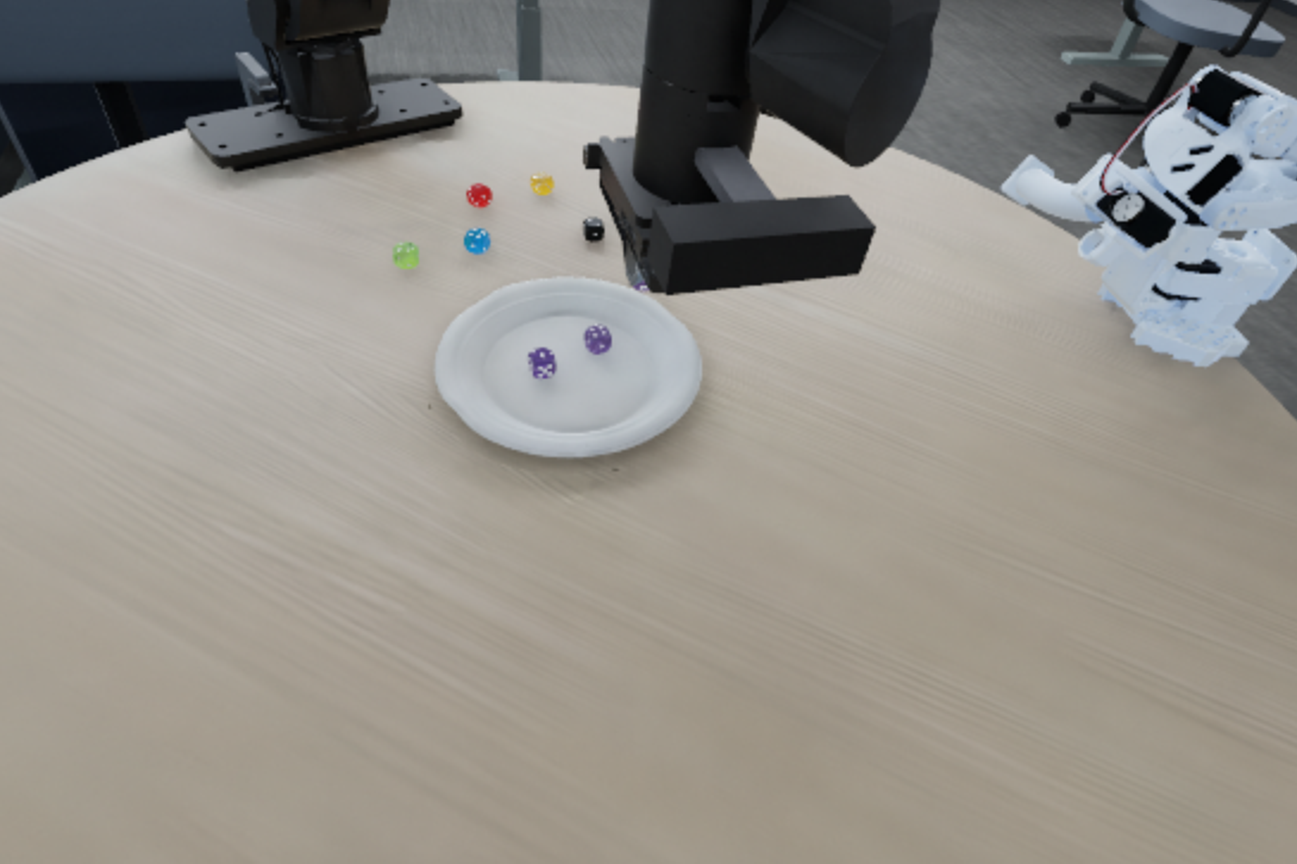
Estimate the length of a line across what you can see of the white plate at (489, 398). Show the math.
Real size ≈ 15.5 cm
Edge pixels: (436, 367), (702, 367)
Size in pixels = 702 - 436 = 266 px
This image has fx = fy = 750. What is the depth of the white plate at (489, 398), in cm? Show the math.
Distance = focal length * real size / size in pixels = 750 * 15.5 / 266 = 43.7 cm
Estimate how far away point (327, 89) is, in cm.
58.2
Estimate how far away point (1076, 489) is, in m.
0.46
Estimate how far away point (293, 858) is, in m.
0.27
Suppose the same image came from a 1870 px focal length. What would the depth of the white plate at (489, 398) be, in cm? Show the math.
Distance = focal length * real size / size in pixels = 1870 * 15.5 / 266 = 109.0 cm
